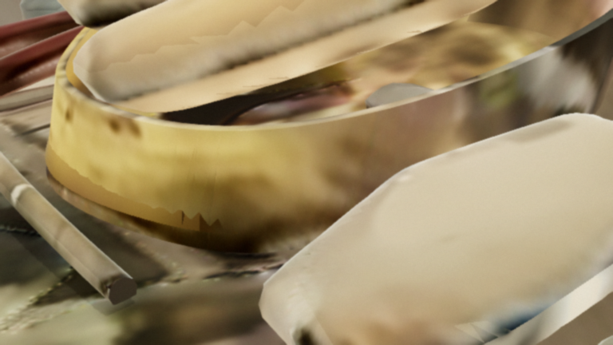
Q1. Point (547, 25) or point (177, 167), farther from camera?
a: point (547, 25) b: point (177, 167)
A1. a: point (547, 25)

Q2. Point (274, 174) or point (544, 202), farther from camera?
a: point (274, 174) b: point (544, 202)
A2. a: point (274, 174)

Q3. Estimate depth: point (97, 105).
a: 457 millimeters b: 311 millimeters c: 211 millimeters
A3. a: 457 millimeters

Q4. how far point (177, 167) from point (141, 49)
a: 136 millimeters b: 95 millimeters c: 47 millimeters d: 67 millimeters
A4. c: 47 millimeters

